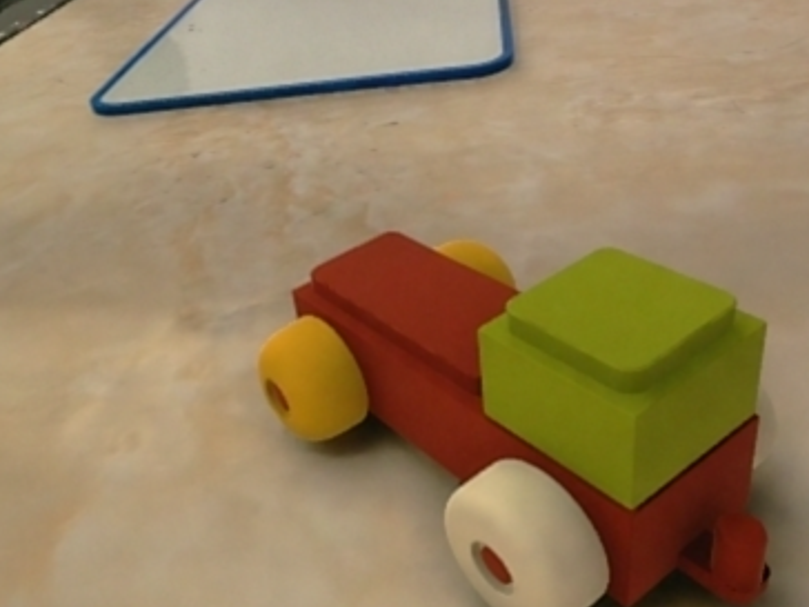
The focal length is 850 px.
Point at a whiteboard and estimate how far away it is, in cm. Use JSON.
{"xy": [441, 12], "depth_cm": 46.9}
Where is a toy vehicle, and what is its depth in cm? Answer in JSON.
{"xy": [532, 530], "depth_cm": 13.4}
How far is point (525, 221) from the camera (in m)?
0.268
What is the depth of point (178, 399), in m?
0.220
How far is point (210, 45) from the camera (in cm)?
49.1
